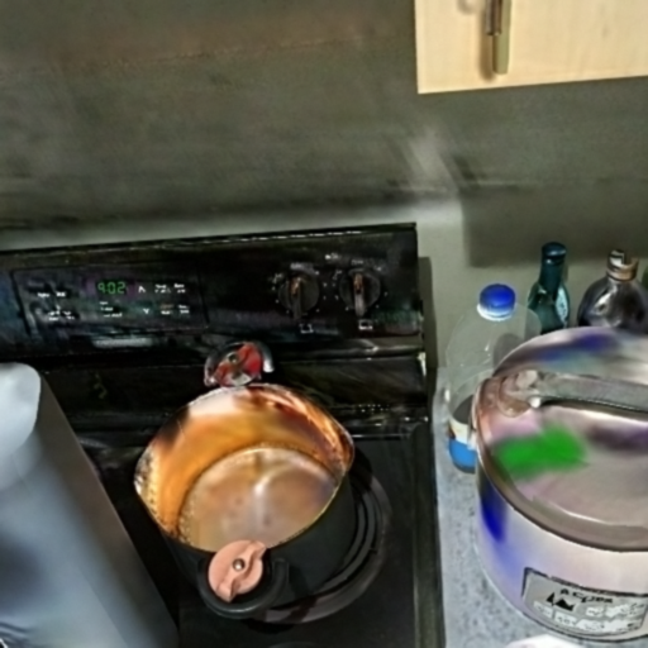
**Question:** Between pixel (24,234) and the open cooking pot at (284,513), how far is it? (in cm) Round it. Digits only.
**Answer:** 51

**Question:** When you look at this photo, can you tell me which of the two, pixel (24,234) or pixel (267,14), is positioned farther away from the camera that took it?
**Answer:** pixel (24,234)

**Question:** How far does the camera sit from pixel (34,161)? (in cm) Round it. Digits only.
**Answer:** 96

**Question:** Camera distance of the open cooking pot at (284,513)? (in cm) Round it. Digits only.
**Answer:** 93

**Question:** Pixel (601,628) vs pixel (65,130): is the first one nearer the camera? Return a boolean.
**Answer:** True

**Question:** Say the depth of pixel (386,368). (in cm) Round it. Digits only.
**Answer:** 100

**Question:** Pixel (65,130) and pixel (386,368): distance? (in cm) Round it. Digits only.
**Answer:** 50

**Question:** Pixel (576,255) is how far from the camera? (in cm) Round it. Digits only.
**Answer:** 101

